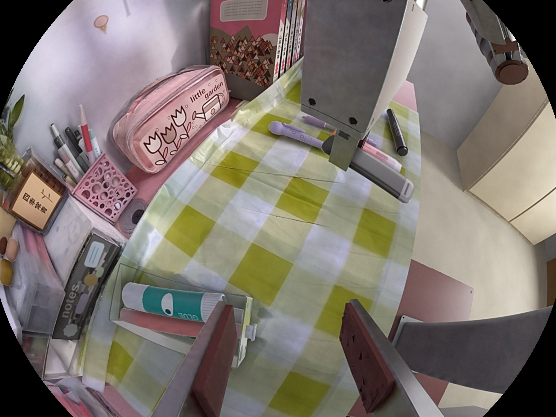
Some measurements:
The depth of the pink pencil case at (192, 100) is 10.1 inches.
Measured from the camera, the farther of the potted plant at (52, 193) and the black whiteboard marker at (400, 150) is the black whiteboard marker.
The z-distance from the camera to the pink pen holder at (100, 188) is 7.7 inches.
The pink pen holder at (100, 188) lies at a distance from the black whiteboard marker at (400, 150) of about 17.9 inches.
From the viewpoint of this photo, the spot at (147, 324) is 6.0 inches away.
In camera coordinates, the spot at (449, 333) has a depth of 10.8 inches.
